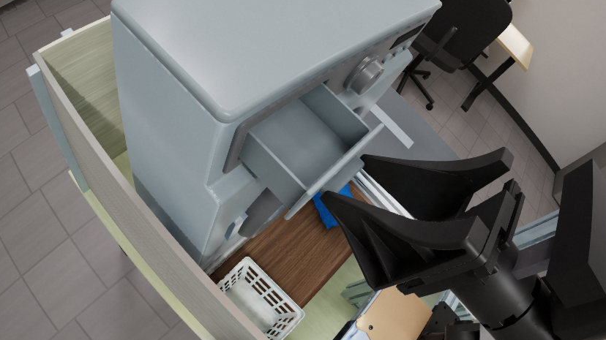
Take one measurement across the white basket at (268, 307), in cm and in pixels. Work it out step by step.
Physical span ≈ 15.1 cm
Edge pixels: (231, 269), (291, 330)
Apparent span = √((291 − 231)² + (330 − 269)²) = 86 px
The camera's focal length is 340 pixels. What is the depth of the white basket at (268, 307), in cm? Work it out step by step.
Depth = focal length × physical span ÷ apparent span = 340 × 15.1 ÷ 86 = 59.7 cm
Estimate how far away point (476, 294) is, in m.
0.188
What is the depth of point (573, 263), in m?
0.112
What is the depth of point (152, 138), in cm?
28.8
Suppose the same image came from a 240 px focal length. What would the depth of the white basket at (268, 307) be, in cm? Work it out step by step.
Depth = focal length × physical span ÷ apparent span = 240 × 15.1 ÷ 86 = 42.1 cm
